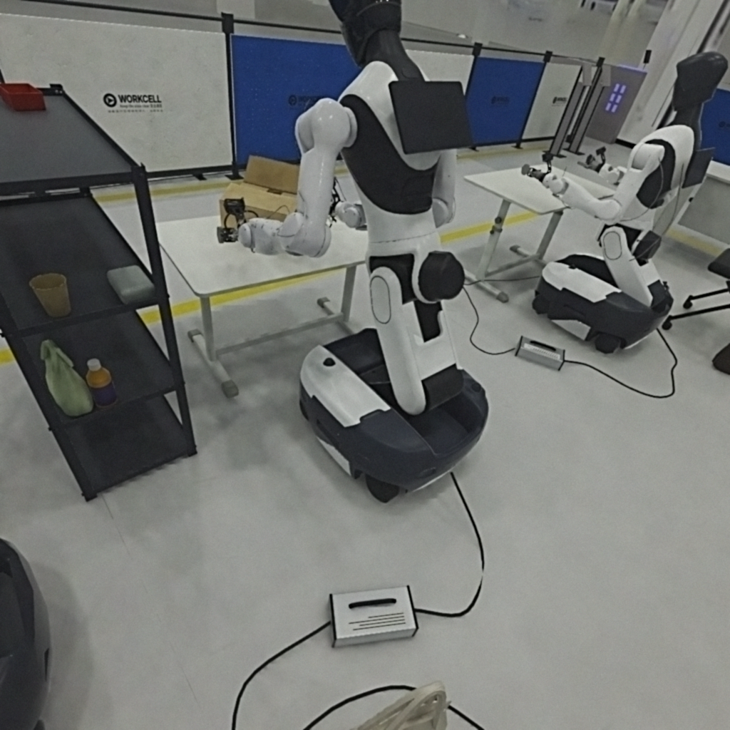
> Now determine: the charger near (351, 622) or the desk near (535, 202), which is farther from the camera?
desk
> Please, the length of the cup (meters)? Number only.
0.11
> Now determine: the cup or the bottle near (106, 396), which is farther from the camera?
bottle
> Length of the straight line joining the charger near (351, 622) and the cup near (56, 289) (meters)? Number only.
1.21
